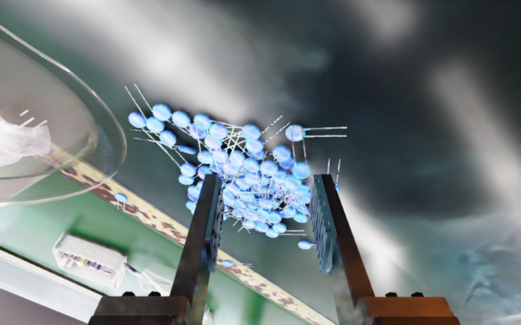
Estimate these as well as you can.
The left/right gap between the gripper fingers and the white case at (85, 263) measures 0.26 m left.
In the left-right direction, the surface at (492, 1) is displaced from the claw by 0.09 m right.
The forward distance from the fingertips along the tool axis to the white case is 0.17 m.
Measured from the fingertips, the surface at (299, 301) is 0.32 m away.
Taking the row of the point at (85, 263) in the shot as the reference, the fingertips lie above it.
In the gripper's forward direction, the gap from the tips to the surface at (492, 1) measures 0.02 m.
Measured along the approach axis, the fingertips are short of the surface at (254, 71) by 0.05 m.
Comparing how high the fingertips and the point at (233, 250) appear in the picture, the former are higher.
